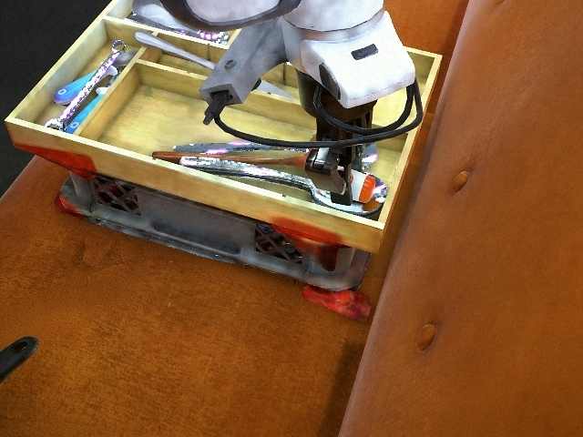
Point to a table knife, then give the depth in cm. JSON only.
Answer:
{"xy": [156, 41], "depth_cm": 87.7}

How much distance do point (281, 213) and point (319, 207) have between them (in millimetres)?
46

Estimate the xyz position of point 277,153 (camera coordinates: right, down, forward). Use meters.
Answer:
(-0.017, -0.076, 0.815)

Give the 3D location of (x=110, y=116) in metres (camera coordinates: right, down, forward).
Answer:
(-0.217, -0.123, 0.835)

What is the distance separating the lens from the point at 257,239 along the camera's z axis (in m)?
0.821

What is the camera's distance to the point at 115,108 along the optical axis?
0.841 m

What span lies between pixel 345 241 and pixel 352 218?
38 mm

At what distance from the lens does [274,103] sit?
83.1 cm

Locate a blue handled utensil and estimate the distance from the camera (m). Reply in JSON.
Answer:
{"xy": [61, 95], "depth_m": 0.845}

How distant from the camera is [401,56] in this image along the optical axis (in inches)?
21.71

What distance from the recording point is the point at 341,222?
28.29 inches

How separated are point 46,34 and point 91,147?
132.2 centimetres

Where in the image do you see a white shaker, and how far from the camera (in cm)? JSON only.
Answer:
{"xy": [361, 189], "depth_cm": 72.4}

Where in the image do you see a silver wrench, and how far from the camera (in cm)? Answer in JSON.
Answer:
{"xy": [103, 70], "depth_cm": 87.1}

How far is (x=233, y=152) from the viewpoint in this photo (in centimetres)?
81.4

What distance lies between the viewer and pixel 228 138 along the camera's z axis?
82.8 centimetres

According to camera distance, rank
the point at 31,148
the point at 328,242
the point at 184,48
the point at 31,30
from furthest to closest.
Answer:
the point at 31,30 > the point at 184,48 > the point at 31,148 > the point at 328,242

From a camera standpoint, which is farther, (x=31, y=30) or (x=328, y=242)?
(x=31, y=30)

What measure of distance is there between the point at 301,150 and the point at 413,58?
0.703 feet

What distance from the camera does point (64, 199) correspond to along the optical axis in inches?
35.18

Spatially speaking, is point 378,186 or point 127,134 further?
point 127,134
